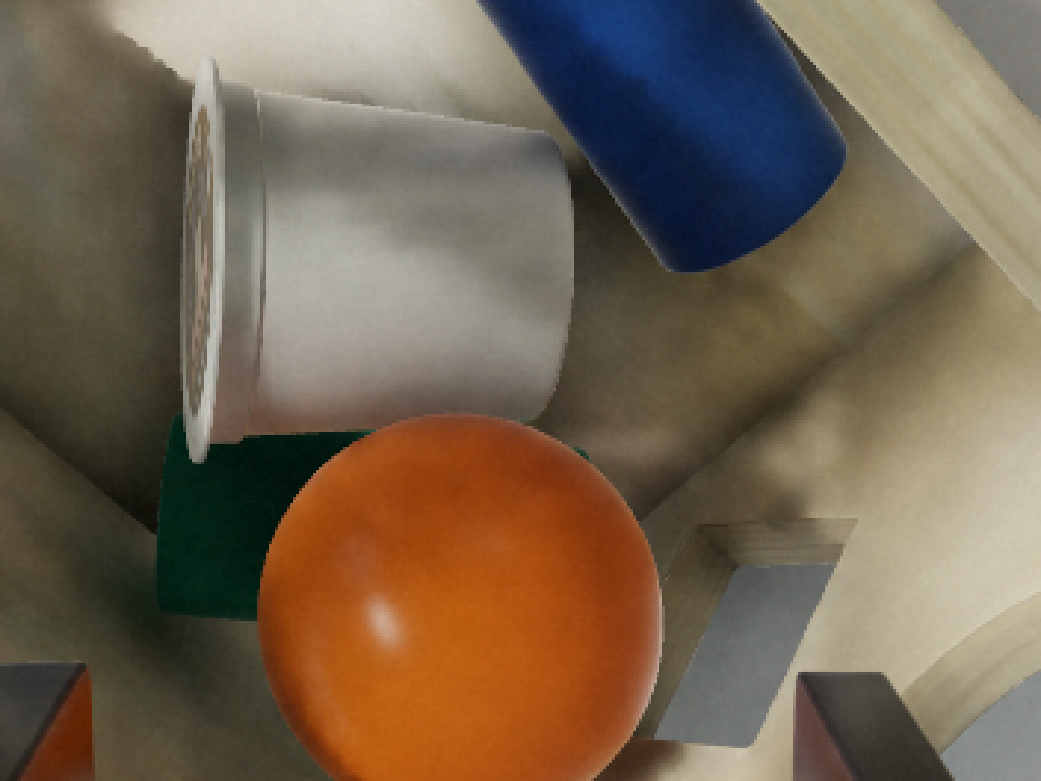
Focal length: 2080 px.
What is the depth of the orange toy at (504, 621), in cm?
24.8
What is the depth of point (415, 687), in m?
0.232
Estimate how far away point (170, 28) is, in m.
0.272
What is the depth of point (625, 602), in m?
0.240
